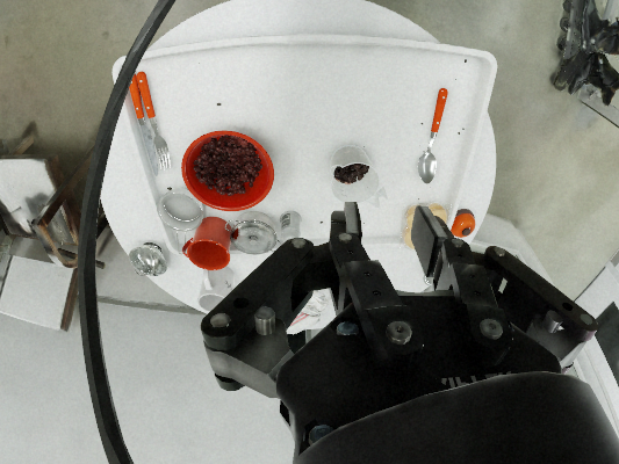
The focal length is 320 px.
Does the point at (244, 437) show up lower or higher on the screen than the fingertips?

The point at (244, 437) is lower in the image.

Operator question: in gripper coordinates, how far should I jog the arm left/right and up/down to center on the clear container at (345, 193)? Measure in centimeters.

The alignment correction needed for the clear container at (345, 193) in the gripper's own frame is 0.2 cm left and 13.5 cm down.

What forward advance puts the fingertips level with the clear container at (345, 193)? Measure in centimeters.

Looks like 37.6 cm.

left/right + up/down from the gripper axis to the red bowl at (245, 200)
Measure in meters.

To center the red bowl at (245, 200) on the tool axis, the gripper moves 0.185 m left and 0.150 m down.

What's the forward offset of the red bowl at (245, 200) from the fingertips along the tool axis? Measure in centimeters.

37.6 cm or so.

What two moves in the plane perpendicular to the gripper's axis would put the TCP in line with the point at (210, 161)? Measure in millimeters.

To line the gripper up with the point at (210, 161) in its own frame, it should move 243 mm left and 72 mm down.

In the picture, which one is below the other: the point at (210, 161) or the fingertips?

In the picture, the fingertips are below the point at (210, 161).

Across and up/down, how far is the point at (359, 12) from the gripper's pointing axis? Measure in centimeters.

The alignment correction needed for the point at (359, 12) in gripper coordinates is 1.4 cm right and 17.7 cm up.

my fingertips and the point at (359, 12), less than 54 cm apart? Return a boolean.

true

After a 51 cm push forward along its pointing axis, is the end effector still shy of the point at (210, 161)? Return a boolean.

false

